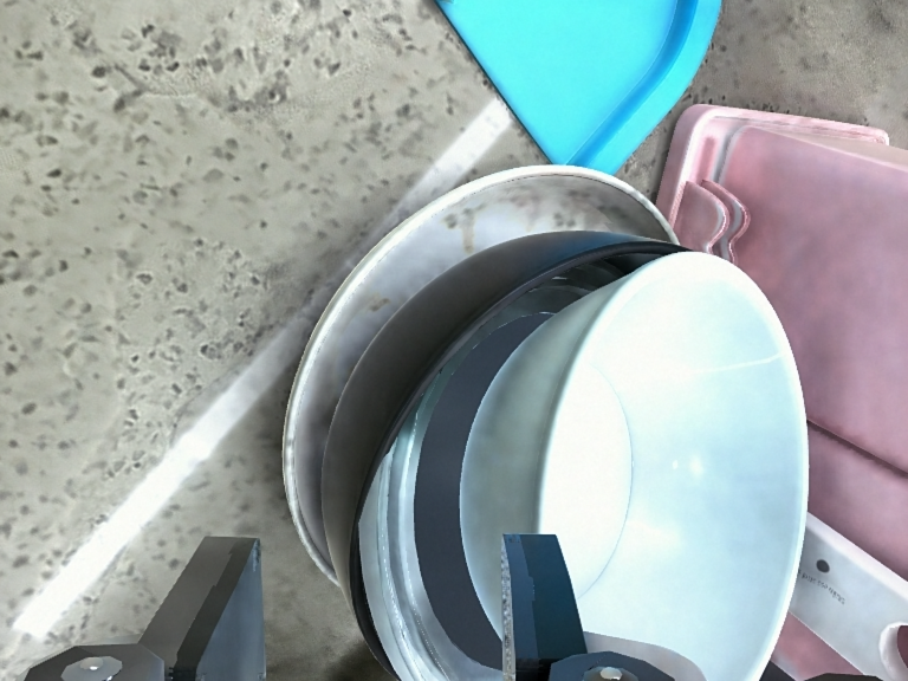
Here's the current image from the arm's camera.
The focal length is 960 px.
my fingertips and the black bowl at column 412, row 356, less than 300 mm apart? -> Yes
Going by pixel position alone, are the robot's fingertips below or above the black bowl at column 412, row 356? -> Below
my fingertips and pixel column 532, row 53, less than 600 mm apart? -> Yes
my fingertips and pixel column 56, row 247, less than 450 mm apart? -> Yes
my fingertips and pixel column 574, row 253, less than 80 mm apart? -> No
